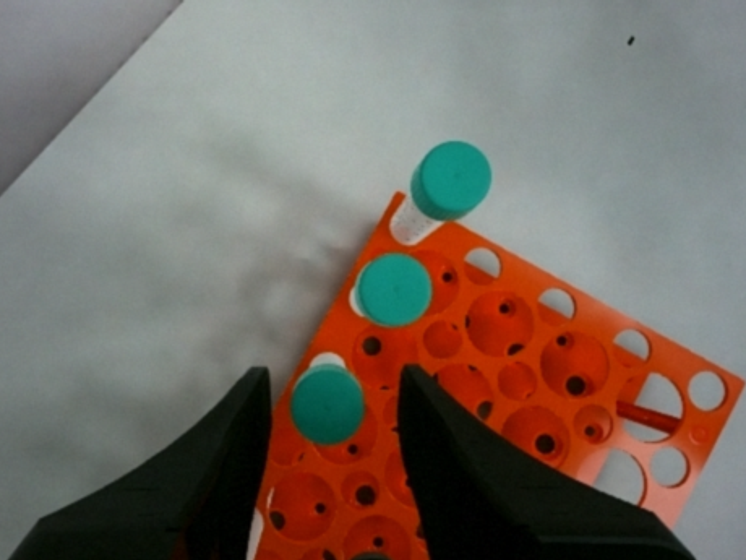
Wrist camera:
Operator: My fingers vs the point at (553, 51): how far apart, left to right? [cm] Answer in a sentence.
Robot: The side offset from the fingertips to the point at (553, 51) works out to 13.4 cm to the right.
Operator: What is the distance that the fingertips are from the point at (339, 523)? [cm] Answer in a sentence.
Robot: The straight-line distance between the gripper tips and the point at (339, 523) is 7.9 cm.
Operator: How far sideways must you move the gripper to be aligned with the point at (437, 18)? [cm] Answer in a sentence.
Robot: Centering the tool tip on the point at (437, 18) calls for a sideways translation of 6.4 cm to the right.
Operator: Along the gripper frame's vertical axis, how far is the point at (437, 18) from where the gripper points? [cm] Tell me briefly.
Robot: It's 14.2 cm up.
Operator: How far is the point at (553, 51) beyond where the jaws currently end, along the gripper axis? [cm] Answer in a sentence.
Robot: The remaining forward travel before the fingers are even with the point at (553, 51) is 16.8 cm.
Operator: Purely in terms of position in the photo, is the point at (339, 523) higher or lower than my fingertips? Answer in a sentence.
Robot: The point at (339, 523) is lower in the photo.
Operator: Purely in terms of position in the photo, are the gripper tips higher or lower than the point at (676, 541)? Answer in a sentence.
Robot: The gripper tips are higher in the photo.
